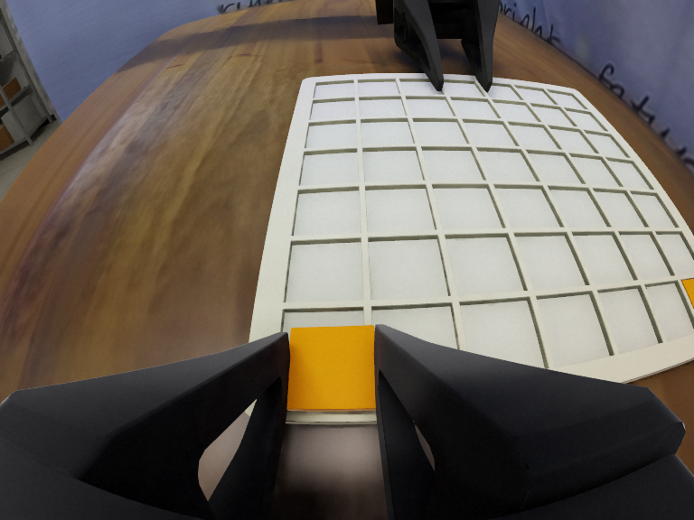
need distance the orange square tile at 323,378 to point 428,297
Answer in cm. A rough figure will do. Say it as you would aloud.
Four centimetres
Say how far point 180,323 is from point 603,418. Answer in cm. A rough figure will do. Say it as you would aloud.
Thirteen centimetres
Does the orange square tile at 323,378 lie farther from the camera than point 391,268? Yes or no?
No
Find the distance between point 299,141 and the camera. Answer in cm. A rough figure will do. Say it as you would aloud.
Seventeen centimetres
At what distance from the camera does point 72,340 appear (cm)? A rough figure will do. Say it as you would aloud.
Eleven centimetres
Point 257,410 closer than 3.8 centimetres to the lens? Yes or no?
No
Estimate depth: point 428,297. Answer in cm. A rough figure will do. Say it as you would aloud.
Eleven centimetres
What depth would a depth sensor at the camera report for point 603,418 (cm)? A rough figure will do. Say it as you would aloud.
Two centimetres
